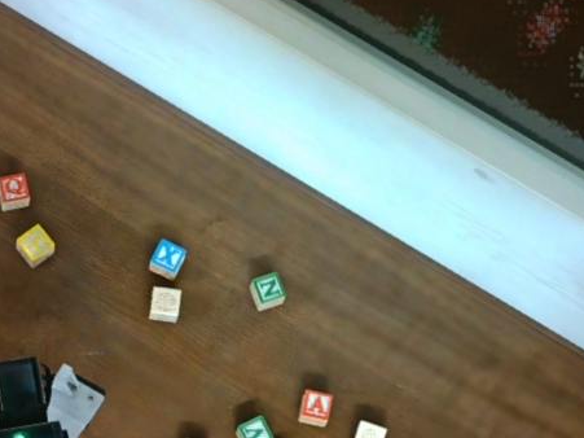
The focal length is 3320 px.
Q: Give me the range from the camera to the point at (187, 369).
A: 363 cm.
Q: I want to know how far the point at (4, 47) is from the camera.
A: 371 cm.
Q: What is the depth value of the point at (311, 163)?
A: 363 cm.
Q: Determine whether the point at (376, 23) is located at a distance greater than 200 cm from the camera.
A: Yes.
